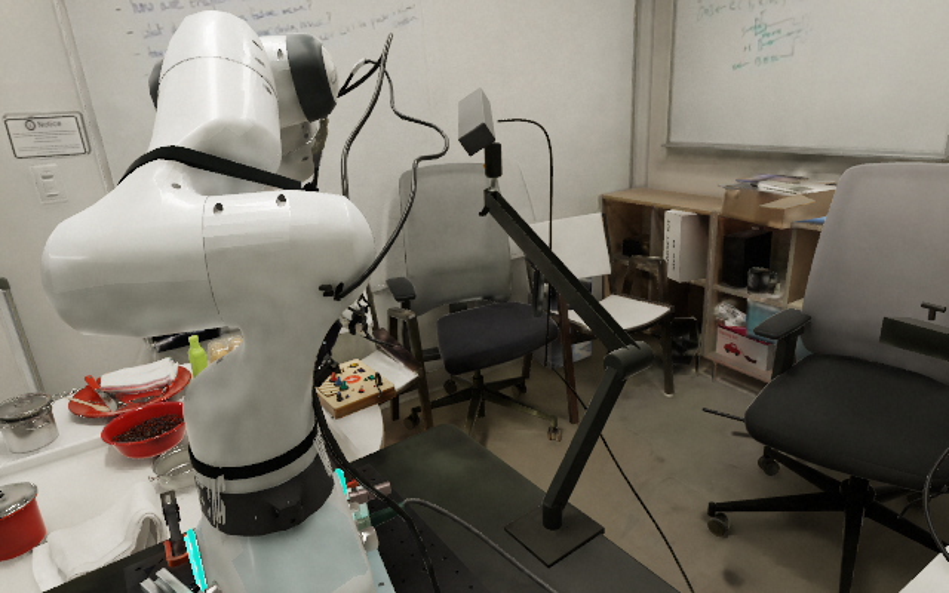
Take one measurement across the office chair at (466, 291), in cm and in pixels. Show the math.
Physical size ≈ 110.8 cm
Edges: (450, 163), (482, 417)
Size in the image = √((482 − 450)² + (417 − 163)²) = 256 px
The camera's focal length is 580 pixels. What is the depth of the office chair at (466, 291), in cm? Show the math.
Depth = focal length × physical size ÷ size in the image = 580 × 110.8 ÷ 256 = 251.0 cm
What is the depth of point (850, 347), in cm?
181.6
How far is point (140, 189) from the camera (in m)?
0.451
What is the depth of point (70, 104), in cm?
181.9
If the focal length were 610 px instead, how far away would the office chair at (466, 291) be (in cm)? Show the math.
Depth = focal length × physical size ÷ size in the image = 610 × 110.8 ÷ 256 = 264.0 cm
